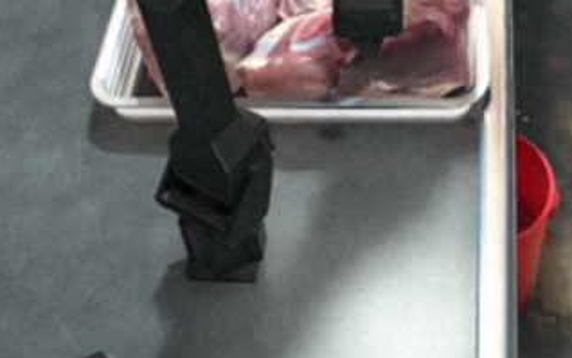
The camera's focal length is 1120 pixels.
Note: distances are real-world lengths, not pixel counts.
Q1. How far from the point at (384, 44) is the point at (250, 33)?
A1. 13.3 centimeters

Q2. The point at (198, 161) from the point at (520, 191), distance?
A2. 98.0 centimeters

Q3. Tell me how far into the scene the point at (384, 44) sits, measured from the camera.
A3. 105.1 centimeters

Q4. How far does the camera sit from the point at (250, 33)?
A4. 108.8 centimeters

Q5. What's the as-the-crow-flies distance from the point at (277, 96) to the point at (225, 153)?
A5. 19.6 centimeters

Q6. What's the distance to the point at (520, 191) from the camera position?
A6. 179.8 centimeters

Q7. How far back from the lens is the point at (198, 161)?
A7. 92.7 centimeters

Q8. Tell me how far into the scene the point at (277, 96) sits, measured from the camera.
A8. 108.9 centimeters

